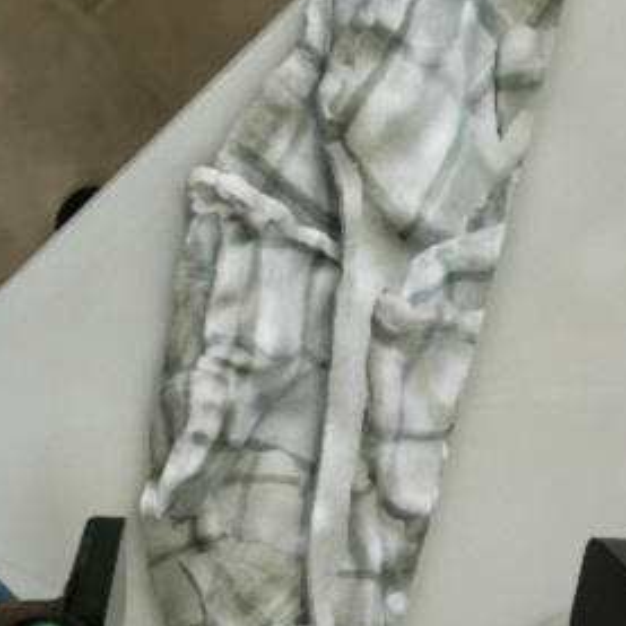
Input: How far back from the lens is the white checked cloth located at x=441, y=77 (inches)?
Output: 11 in.
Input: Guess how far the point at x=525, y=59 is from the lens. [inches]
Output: 11 in.
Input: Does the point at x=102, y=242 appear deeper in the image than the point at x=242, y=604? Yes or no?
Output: No.
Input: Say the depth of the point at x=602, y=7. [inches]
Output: 12 in.
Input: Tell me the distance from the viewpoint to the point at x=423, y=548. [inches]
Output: 14 in.
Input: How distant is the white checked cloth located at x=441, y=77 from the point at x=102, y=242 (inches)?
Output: 5 in.
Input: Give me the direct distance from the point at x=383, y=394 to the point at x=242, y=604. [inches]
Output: 4 in.
